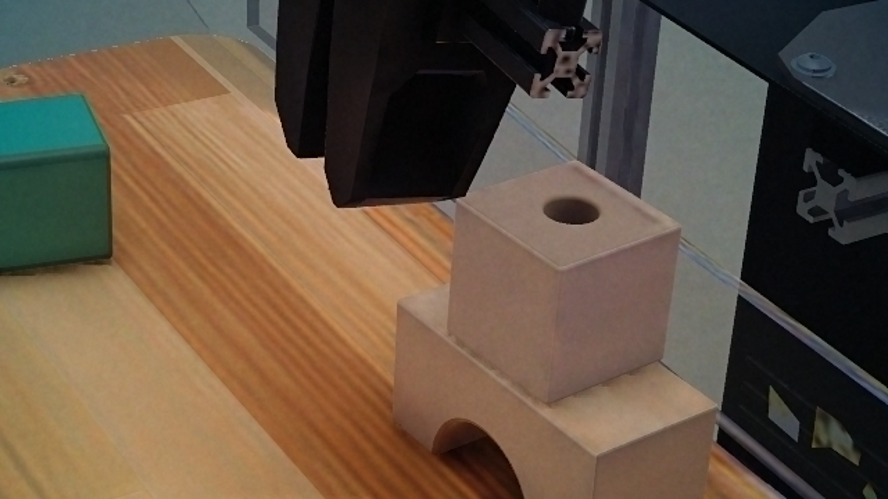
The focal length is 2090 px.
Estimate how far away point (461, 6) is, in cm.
30.5
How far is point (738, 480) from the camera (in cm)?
40.7
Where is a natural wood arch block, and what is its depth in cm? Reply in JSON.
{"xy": [643, 447], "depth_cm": 37.0}
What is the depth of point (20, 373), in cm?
42.6
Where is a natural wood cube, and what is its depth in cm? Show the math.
Position in the image: (577, 282)
Edge pixels: (451, 274), (672, 290)
Span in pixels = √((672 - 451)² + (290 - 274)²) = 222 px
Physical span ≈ 4.1 cm
Depth = focal length · physical span / span in pixels = 2090 · 4.1 / 222 = 38.6 cm
